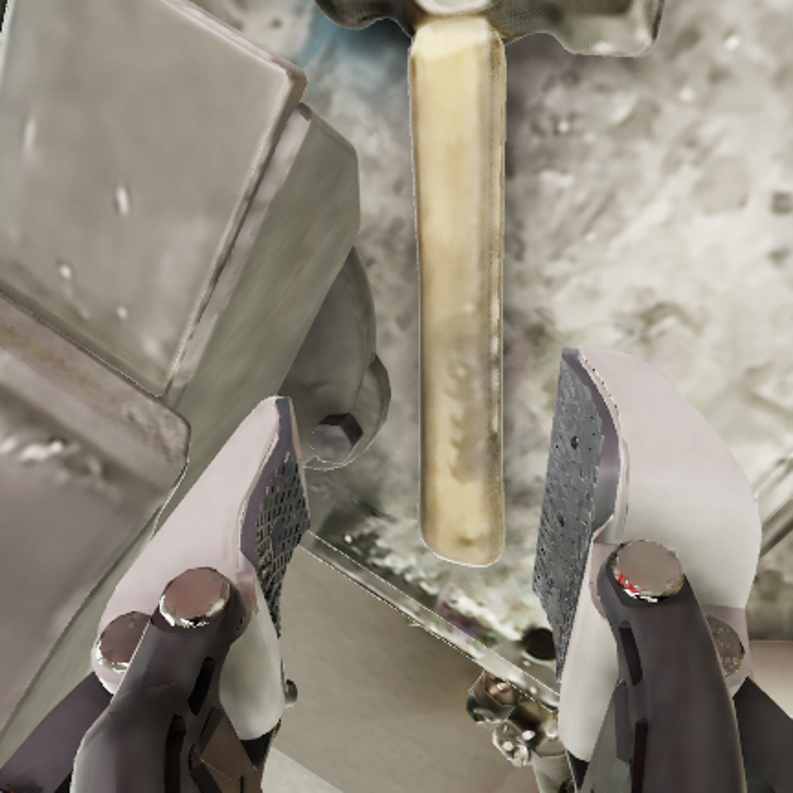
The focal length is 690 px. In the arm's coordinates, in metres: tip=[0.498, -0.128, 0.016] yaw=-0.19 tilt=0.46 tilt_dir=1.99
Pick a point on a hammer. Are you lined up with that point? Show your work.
Hammer: pixel (461, 122)
Spot straight below the gripper: (511, 294)
Error right in the image: about -0.010 m
Error up in the image: about 0.050 m
Image right, in the arm's axes = (cos(yaw), sin(yaw)) = (cos(-0.19), sin(-0.19)) = (0.982, -0.189)
Image up, in the arm's axes = (-sin(yaw), cos(yaw)) = (0.189, 0.982)
Move = error right * image right + error up * image up = -0.010 * (0.982, -0.189) + 0.050 * (0.189, 0.982) = (0.000, 0.051) m
Goal = tip + move = (0.498, -0.128) + (0.000, 0.051) = (0.498, -0.077) m
Length of the move = sqrt(0.000^2 + 0.051^2) = 0.051 m
Lined up (within 0.02 m)? 0.051 >= 0.02, so no
